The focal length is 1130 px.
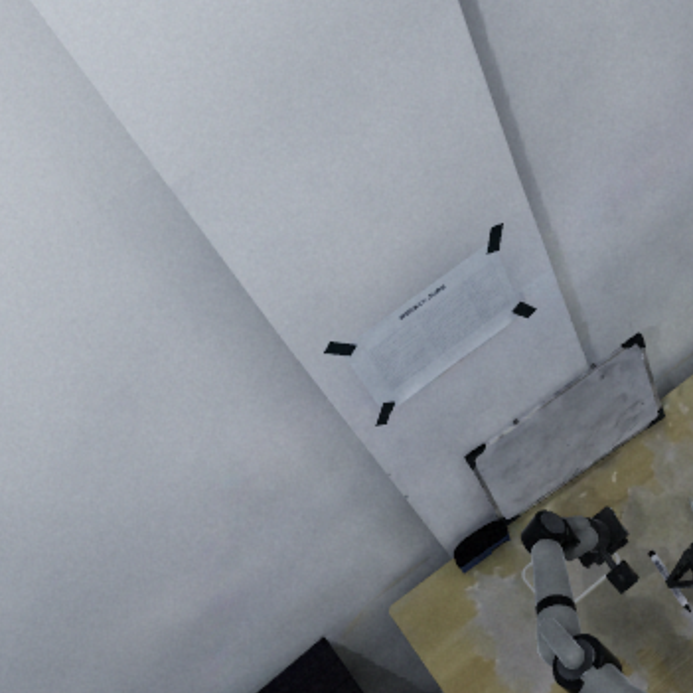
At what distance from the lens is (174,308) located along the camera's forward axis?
1.533m

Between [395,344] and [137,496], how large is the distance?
45.4cm

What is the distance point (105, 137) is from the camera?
1.298m

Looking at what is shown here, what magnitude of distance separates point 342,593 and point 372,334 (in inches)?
29.99

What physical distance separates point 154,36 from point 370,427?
2.821 ft

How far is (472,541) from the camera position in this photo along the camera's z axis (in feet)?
7.504

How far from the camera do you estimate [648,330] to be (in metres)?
2.238

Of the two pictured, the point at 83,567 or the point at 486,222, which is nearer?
the point at 486,222

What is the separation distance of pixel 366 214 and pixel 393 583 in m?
1.072

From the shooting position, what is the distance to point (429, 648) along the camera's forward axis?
2259 millimetres

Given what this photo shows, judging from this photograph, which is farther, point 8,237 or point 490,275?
point 490,275

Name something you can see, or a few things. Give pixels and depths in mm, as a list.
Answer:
- whiteboard (573,419): 2183 mm

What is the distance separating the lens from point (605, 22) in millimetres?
1589

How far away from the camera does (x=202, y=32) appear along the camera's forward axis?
121.8 centimetres

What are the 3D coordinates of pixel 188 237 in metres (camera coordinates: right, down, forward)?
(-0.202, -0.140, 1.461)

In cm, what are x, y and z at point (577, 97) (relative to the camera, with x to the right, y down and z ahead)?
(34.6, -37.3, 166.6)

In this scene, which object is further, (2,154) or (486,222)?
(486,222)

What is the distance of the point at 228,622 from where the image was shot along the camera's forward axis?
2.131 metres
